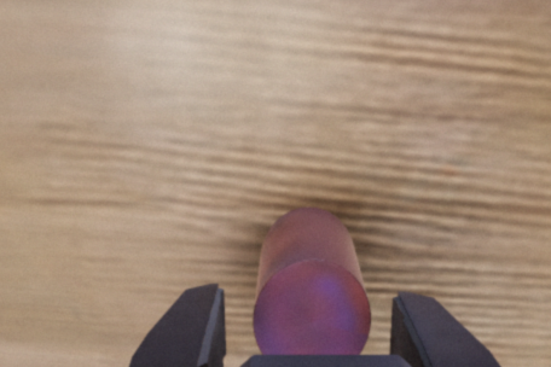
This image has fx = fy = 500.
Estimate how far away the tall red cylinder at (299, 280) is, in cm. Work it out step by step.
Real span ≈ 3.3 cm
Opposite edges: (257, 280), (363, 280)
Span in the image = 363 − 257 = 106 px
Distance from the camera = focal length × real span / span in the image = 500 × 3.3 / 106 = 15.6 cm
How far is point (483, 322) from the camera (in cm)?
19.4
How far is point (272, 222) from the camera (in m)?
0.185
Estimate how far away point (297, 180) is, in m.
0.181
